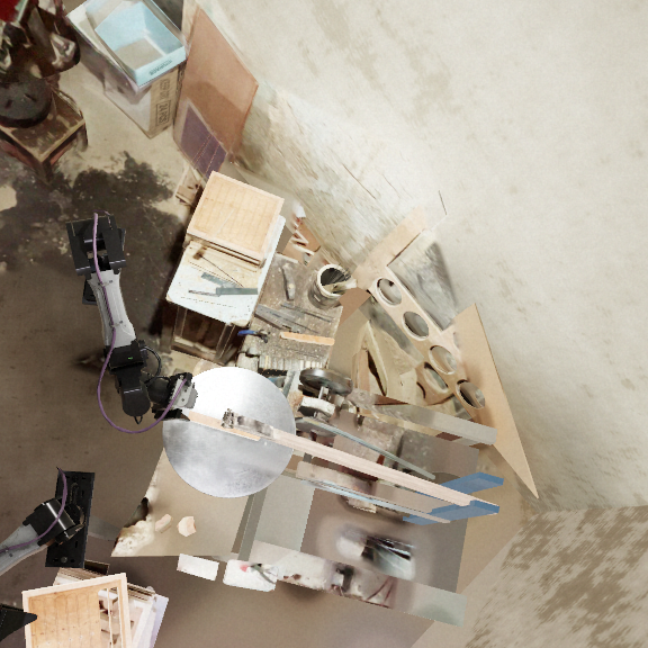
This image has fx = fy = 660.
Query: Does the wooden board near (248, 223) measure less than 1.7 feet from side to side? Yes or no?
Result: Yes.
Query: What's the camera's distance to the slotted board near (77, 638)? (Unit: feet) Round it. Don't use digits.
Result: Five feet.
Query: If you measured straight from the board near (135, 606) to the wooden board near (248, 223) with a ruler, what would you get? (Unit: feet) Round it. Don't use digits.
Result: Four feet.
